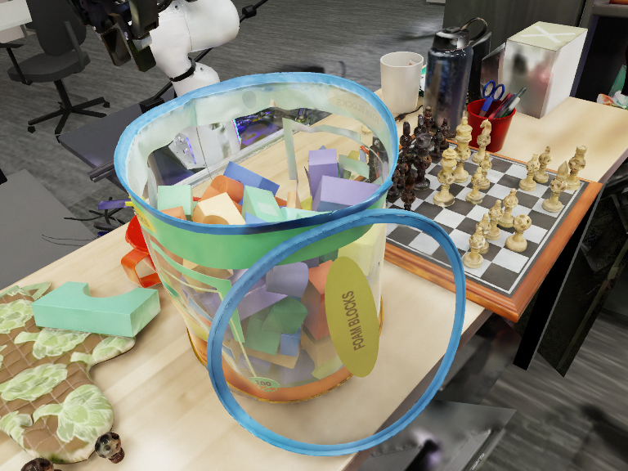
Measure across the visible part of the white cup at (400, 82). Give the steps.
Real span ≈ 9.1 cm
Edge pixels: (381, 82), (420, 82)
Span in pixels = 420 − 381 = 39 px
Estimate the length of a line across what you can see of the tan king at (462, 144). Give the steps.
Real span ≈ 12.5 cm
Edge pixels: (460, 183), (464, 116)
Span in pixels = √((464 − 460)² + (183 − 116)²) = 67 px
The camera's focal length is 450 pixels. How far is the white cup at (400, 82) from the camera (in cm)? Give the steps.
Distance = focal length × real span ÷ span in pixels = 450 × 9.1 ÷ 39 = 105.0 cm
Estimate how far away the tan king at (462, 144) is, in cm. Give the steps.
Distance = focal length × real span ÷ span in pixels = 450 × 12.5 ÷ 67 = 84.0 cm
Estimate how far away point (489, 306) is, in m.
0.62
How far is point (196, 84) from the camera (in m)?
1.06
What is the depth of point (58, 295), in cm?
64.3
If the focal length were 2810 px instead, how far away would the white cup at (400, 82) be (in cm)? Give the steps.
Distance = focal length × real span ÷ span in pixels = 2810 × 9.1 ÷ 39 = 655.7 cm
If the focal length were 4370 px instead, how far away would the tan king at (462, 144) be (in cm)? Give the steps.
Distance = focal length × real span ÷ span in pixels = 4370 × 12.5 ÷ 67 = 815.3 cm
